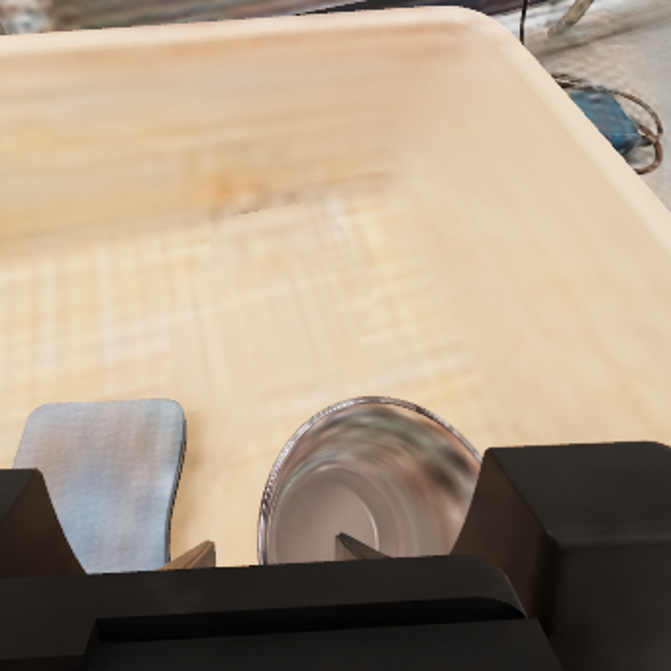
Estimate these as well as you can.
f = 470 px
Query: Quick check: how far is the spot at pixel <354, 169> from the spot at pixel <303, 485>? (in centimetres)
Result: 18.4 cm
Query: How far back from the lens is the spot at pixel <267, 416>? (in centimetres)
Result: Roughly 25.3 cm from the viewpoint.
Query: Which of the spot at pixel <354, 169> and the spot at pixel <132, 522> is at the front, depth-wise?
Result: The spot at pixel <132, 522> is closest.
